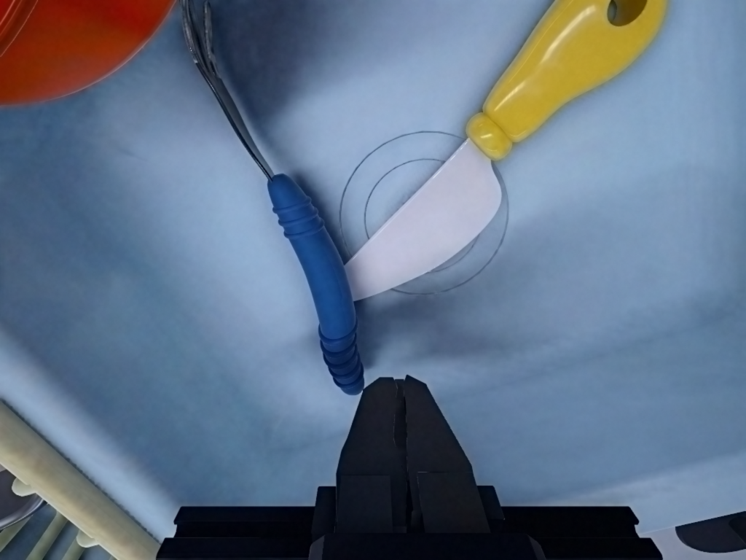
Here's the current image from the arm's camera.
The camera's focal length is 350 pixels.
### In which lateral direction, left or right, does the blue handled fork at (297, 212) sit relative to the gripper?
left

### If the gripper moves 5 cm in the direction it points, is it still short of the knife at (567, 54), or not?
nope

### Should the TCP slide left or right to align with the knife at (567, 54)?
right

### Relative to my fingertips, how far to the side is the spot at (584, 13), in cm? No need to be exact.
right by 5

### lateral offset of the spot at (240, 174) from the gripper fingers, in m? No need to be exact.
left by 0.05

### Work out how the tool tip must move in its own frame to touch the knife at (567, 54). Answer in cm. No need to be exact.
right by 5, up by 10, forward by 2

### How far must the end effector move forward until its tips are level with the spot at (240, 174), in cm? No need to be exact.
4

